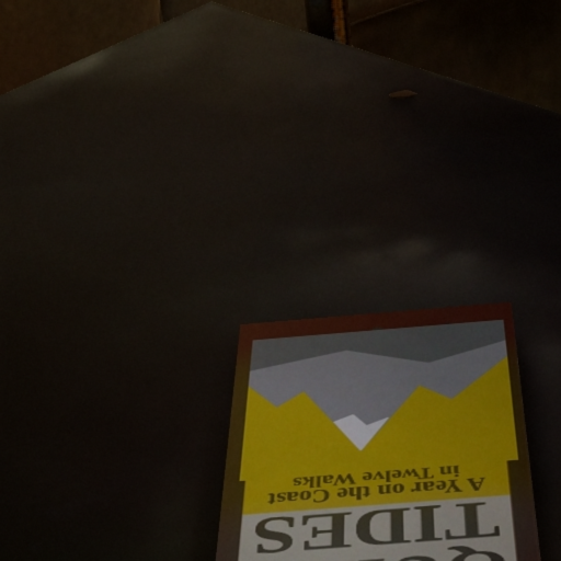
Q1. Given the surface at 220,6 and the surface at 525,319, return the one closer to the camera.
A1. surface at 525,319

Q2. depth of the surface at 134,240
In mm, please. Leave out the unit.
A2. 926

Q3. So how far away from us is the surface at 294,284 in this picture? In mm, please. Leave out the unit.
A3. 876

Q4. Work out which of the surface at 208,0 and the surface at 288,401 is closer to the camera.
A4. surface at 288,401

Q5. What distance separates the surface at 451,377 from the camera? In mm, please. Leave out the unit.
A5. 760

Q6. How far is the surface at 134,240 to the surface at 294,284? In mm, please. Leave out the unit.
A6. 89

